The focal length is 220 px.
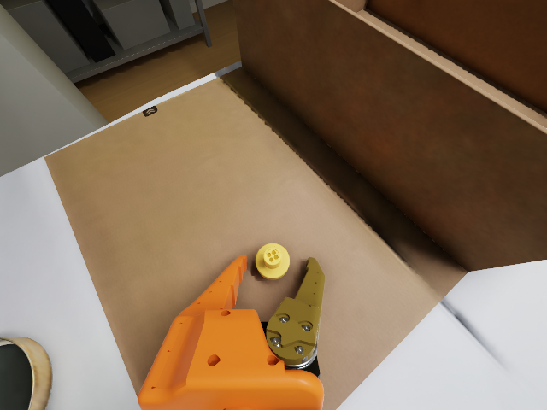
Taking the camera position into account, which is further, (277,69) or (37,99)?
(37,99)

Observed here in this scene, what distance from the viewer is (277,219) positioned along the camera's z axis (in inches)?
7.38

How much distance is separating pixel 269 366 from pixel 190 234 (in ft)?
0.424

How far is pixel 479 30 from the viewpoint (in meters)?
0.240

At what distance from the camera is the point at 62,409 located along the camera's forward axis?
138mm

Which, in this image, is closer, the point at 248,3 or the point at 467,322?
the point at 467,322

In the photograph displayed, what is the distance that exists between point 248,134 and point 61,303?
20.3cm

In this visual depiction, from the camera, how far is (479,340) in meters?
0.153

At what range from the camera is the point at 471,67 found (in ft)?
0.862

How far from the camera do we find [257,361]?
0.078 m

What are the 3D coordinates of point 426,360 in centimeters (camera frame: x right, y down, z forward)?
(10.3, 10.5, 14.9)

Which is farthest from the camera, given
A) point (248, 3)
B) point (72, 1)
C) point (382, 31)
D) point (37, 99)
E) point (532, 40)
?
point (72, 1)

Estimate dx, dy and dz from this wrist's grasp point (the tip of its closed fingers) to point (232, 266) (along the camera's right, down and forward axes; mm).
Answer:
(-21, 1, -22)

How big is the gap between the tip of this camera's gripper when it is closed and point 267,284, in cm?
2.0

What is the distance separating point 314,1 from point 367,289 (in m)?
0.200

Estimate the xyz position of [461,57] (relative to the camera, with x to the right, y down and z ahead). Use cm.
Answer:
(22.5, -17.6, 26.5)

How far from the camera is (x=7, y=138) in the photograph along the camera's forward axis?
536 mm

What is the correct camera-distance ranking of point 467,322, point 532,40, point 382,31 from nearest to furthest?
point 382,31 < point 467,322 < point 532,40

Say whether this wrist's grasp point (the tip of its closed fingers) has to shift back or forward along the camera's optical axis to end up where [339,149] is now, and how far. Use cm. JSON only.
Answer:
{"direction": "forward", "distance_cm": 3.6}

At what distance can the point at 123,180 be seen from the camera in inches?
7.96

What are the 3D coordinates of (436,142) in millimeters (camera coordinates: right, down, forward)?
(97, -38, 132)

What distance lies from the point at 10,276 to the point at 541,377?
38.2 cm

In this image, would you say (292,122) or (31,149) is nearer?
(292,122)

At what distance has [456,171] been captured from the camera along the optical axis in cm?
13.2

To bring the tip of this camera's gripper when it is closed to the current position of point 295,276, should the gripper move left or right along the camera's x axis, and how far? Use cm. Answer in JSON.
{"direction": "right", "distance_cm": 2.3}

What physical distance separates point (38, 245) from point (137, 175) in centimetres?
9.2

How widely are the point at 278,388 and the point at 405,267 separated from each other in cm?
14.2
